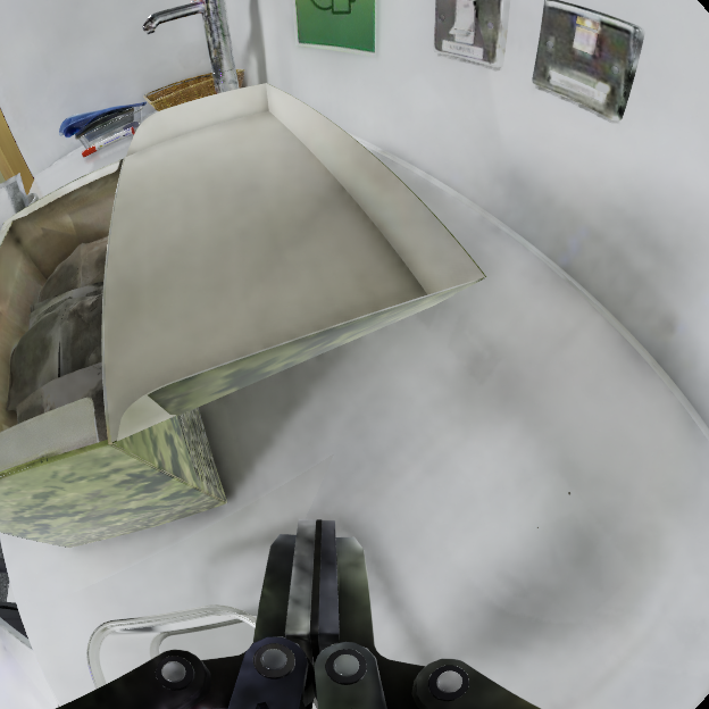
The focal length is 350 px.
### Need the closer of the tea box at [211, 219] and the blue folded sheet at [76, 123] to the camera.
the tea box

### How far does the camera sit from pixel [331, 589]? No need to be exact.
about 6 cm

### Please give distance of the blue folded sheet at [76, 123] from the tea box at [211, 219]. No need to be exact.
about 75 cm

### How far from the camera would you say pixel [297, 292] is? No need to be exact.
about 13 cm

